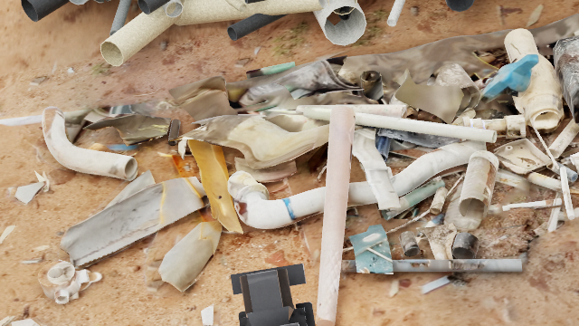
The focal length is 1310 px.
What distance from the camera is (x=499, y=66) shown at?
2.487 meters

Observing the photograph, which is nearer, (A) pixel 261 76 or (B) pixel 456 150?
(B) pixel 456 150

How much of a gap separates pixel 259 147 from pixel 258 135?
24 millimetres

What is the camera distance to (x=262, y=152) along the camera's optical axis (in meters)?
2.406

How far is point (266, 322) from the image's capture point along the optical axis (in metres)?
1.510

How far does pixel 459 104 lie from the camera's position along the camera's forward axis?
2.371 meters

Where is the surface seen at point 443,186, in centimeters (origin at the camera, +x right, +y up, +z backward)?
(26.8, -4.2, -227.9)

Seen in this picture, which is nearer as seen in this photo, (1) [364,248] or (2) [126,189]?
(1) [364,248]

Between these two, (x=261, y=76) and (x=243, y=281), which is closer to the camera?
(x=243, y=281)

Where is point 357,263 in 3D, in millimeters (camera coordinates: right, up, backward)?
(111, -164, -2126)

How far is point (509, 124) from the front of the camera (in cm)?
234.0

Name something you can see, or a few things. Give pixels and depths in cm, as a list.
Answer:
- long straight pipe (422, 125): 234.2 cm
- white curved pipe (107, 167): 242.3 cm
- pink tube (340, 174): 222.2 cm

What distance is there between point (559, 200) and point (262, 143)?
0.554 metres

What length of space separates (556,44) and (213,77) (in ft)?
2.152

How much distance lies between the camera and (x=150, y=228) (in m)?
2.309

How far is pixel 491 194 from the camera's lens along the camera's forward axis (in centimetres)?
221.7

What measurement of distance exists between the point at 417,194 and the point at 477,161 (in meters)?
0.117

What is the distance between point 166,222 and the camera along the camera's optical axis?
7.572ft
